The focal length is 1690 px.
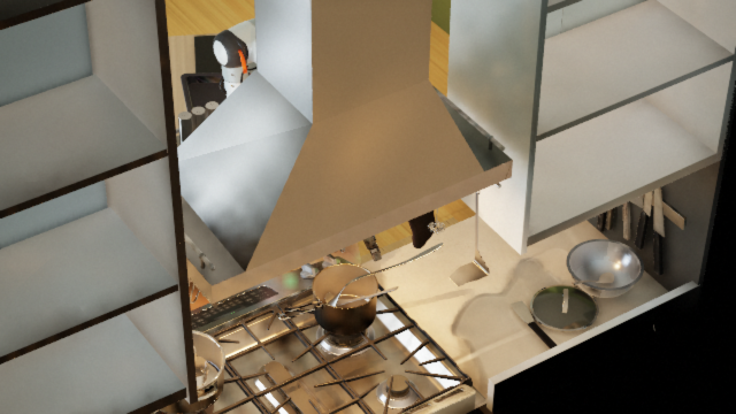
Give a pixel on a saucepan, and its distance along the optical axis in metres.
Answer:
(334, 282), 4.501 metres

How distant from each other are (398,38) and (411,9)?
0.210ft

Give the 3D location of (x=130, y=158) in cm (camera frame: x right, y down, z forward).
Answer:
(-43.9, -9.0, 313.1)

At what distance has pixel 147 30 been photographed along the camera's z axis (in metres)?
3.024

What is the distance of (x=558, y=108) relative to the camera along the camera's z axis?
3834 mm

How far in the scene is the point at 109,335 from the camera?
12.064ft

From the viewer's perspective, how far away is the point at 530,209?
4.023 meters

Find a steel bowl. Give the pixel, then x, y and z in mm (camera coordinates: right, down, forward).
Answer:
[579, 265], at (580, 160, 4651)

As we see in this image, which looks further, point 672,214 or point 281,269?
point 672,214

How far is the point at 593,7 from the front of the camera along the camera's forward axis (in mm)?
4097

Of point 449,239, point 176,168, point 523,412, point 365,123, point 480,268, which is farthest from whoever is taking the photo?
point 449,239

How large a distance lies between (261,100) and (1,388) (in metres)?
0.819

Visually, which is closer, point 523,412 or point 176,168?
point 176,168

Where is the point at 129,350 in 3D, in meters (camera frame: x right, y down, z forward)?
(-0.514, 0.308, 3.642)

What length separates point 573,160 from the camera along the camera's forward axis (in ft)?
13.682

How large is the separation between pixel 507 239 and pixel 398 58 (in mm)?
783

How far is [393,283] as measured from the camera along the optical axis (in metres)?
4.635

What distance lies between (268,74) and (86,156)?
18.37 inches

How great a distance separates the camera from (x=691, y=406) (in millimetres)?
4894

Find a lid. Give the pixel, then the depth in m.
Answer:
(564, 307), 4.506 m
